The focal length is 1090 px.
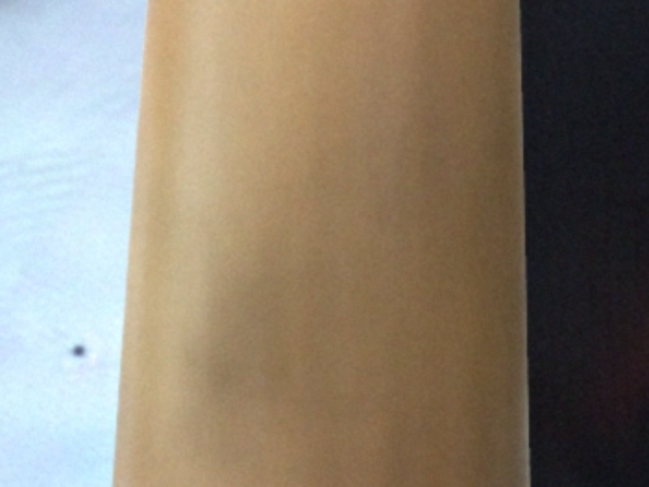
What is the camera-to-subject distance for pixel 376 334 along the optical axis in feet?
0.323

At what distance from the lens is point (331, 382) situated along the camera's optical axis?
98 mm

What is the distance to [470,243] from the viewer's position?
10.2 cm

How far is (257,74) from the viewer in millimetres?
100

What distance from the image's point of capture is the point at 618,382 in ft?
0.572

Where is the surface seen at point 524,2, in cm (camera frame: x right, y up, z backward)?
(3.3, 4.0, -17.7)

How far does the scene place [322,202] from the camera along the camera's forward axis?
0.098m

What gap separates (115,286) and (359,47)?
0.618 ft

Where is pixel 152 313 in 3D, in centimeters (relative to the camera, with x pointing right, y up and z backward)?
(-1.7, -0.7, -10.5)

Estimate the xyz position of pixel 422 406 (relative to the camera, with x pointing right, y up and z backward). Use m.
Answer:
(0.009, -0.015, -0.099)

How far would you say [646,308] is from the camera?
17.3cm

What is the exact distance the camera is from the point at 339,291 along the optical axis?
0.098 metres

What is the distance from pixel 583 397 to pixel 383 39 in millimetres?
94

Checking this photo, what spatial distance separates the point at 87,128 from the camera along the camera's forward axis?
0.281 meters
